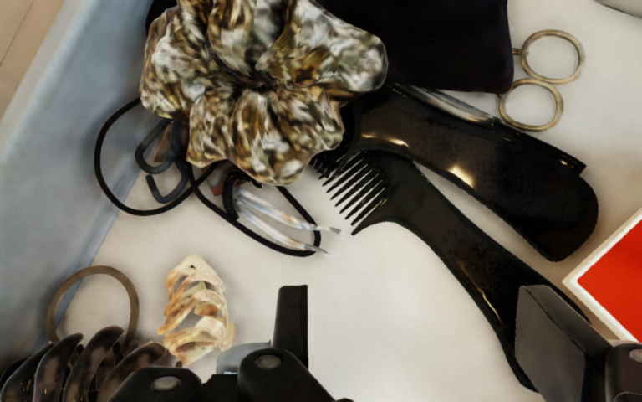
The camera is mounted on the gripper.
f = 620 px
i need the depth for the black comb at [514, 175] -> I'd say 27.0 cm.
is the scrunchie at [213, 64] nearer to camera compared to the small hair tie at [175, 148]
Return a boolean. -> true
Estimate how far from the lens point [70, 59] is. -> Roughly 29.3 cm from the viewpoint.
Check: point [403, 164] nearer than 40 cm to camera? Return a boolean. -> true
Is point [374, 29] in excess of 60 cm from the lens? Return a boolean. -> false
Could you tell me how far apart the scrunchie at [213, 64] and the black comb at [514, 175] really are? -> Looks like 14.0 cm.
